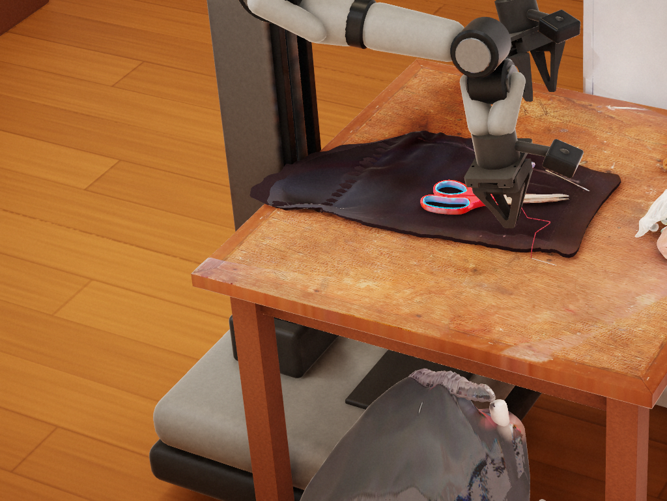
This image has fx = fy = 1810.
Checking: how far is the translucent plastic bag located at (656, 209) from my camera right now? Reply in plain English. 8 feet or so.
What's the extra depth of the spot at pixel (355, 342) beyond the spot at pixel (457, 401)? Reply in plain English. 2 feet farther.
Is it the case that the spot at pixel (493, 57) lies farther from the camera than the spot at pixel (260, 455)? no
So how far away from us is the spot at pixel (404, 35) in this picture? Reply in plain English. The spot at pixel (404, 35) sits about 8 feet away.
